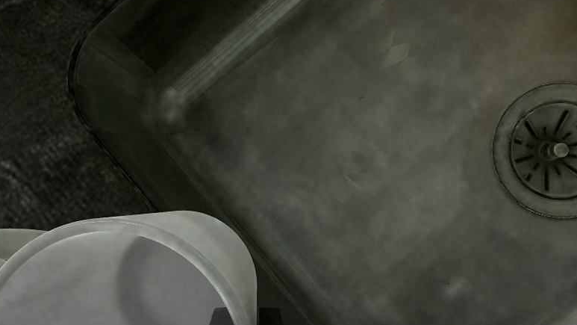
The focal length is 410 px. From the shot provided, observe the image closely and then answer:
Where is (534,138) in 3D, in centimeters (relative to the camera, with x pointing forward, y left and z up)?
(38.7, -21.8, 2.1)

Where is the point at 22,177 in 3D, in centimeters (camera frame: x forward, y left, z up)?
(21.2, 14.6, -0.8)

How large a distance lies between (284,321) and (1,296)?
19.1 cm

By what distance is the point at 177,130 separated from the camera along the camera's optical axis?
35.5 centimetres

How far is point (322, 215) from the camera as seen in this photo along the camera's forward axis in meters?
0.36

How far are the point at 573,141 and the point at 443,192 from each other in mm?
129

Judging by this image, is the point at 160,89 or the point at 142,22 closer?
the point at 142,22

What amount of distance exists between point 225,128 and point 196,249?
0.857 feet

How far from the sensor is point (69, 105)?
0.21 meters

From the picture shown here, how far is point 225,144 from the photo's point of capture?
358mm

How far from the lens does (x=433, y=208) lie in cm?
36.4

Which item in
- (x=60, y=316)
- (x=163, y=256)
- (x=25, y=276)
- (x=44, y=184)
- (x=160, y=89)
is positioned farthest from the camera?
(x=160, y=89)

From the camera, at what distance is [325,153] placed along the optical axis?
0.36 meters

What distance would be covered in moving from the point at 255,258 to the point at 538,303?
241 millimetres

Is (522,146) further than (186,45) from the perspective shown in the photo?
Yes

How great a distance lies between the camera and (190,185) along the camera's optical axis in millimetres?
316

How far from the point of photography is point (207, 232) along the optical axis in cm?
13.7
